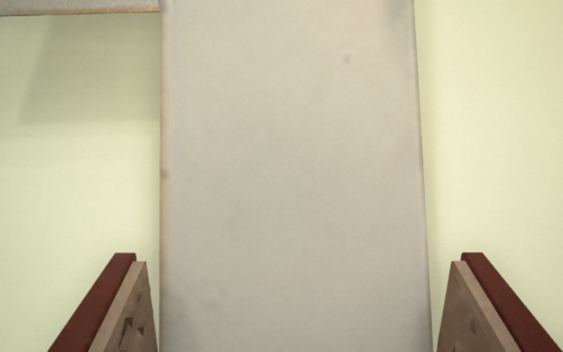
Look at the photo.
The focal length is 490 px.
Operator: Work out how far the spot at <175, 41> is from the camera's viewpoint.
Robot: 96 millimetres
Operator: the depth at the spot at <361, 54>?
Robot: 96 millimetres
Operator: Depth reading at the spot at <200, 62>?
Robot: 95 millimetres
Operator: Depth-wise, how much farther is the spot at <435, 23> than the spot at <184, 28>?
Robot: 33 millimetres
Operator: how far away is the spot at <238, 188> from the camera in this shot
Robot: 93 millimetres
